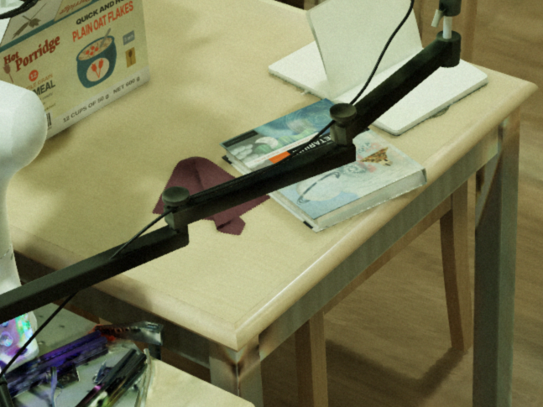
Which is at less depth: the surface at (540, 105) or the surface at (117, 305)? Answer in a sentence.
Of the surface at (540, 105) and the surface at (117, 305), the shallower in depth is the surface at (117, 305).
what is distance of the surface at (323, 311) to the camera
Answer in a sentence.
In this image, the depth of the surface at (323, 311) is roughly 3.19 meters.
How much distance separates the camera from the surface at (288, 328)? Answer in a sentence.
From the viewpoint of this photo, the surface at (288, 328) is 2.69 meters away.
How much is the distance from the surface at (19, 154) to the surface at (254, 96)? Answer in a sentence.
The surface at (19, 154) and the surface at (254, 96) sit about 0.78 meters from each other.
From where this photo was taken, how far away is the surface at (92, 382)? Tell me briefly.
The surface at (92, 382) sits 2.52 meters from the camera.
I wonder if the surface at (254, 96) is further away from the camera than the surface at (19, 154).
Yep.
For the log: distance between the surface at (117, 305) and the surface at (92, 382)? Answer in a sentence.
The surface at (117, 305) and the surface at (92, 382) are 0.22 meters apart.
